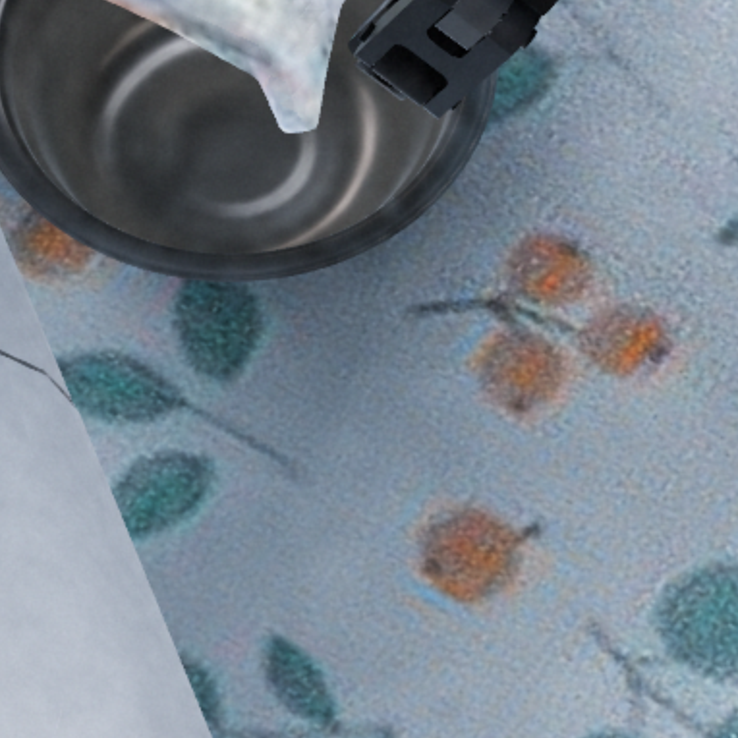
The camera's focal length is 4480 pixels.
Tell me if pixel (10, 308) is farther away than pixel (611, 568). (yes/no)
no

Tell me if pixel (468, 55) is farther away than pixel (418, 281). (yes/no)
no

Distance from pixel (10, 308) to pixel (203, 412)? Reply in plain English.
Best guess: 425 millimeters.

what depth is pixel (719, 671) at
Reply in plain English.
Roughly 1083 millimeters.

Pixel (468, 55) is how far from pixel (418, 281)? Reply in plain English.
Close to 158 millimeters.

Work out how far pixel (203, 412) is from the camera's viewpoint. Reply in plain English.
Looks like 1114 millimeters.

